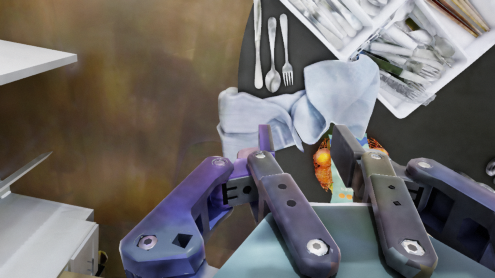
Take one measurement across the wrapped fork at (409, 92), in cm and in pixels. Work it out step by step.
Physical span: about 12.5 cm
Edges: (379, 81), (430, 101)
Span in pixels = sqrt((430 - 379)^2 + (101 - 81)^2) = 55 px
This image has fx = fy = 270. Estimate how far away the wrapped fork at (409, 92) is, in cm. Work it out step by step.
Depth = focal length * physical span / span in pixels = 270 * 12.5 / 55 = 61.4 cm
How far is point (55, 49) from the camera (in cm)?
137.2
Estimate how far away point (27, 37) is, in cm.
135.0
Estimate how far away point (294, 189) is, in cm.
9.4
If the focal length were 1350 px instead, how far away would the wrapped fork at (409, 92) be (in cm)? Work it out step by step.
Depth = focal length * physical span / span in pixels = 1350 * 12.5 / 55 = 306.8 cm
